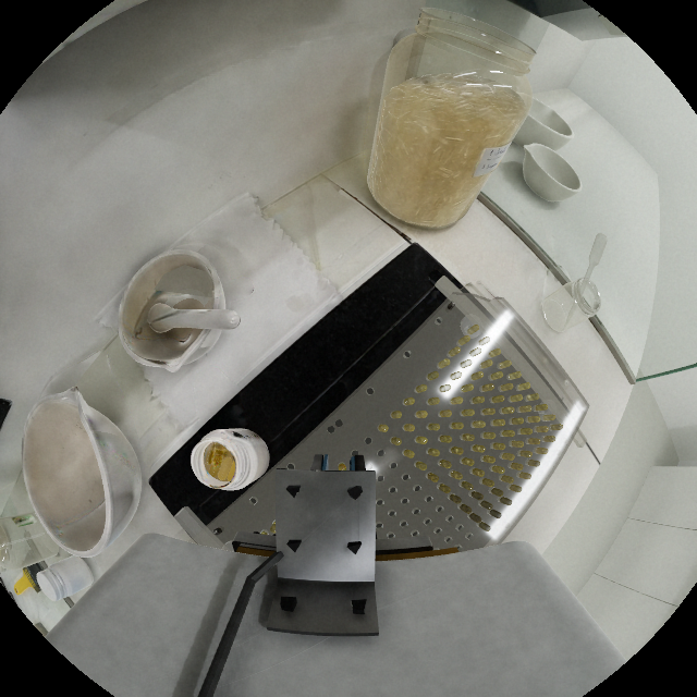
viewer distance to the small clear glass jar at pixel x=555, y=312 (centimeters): 30.5
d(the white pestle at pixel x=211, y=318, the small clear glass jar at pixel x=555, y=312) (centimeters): 38.7
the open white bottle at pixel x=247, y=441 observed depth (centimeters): 20.9
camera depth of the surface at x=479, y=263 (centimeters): 34.3
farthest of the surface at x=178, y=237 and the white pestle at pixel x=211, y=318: surface at x=178, y=237
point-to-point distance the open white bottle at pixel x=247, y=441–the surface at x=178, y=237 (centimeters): 23.5
